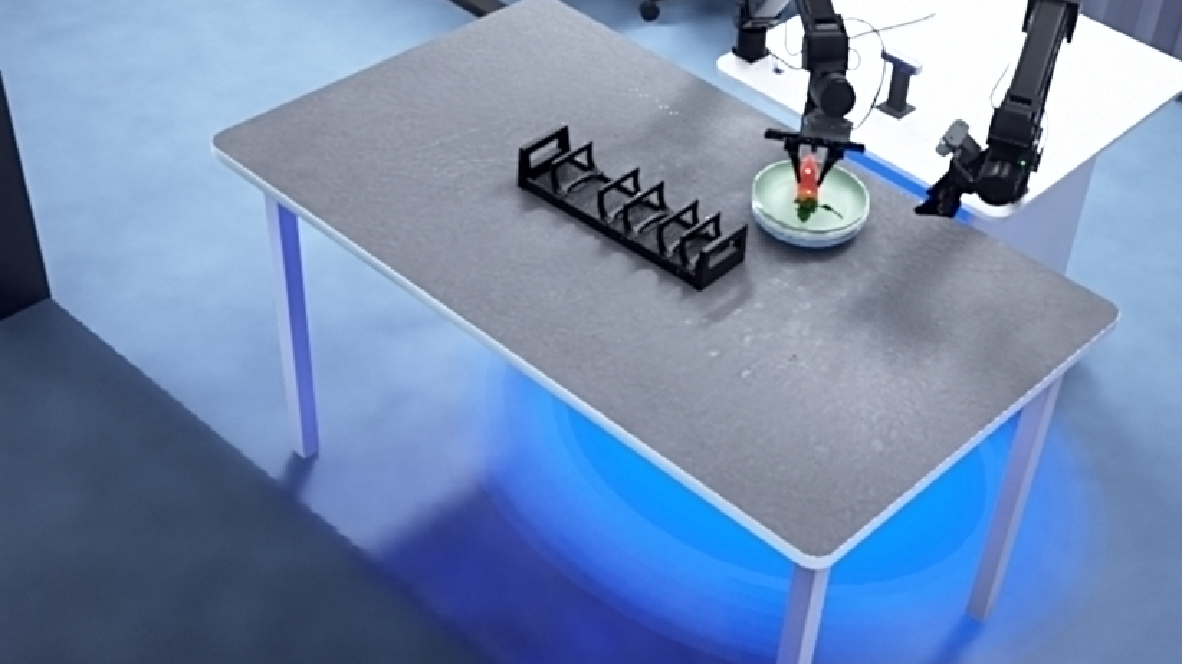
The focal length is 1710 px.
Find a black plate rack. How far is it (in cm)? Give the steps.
Location: (626, 211)
Opposite edges: (520, 146), (737, 265)
Apparent span = √((737 - 520)² + (265 - 146)²) = 247 px
Real span ≈ 43.0 cm
Distance from the camera = focal length · real span / apparent span = 1710 · 43.0 / 247 = 297.7 cm
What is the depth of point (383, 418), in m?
3.587
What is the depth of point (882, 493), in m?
2.483
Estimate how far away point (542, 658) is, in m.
3.162
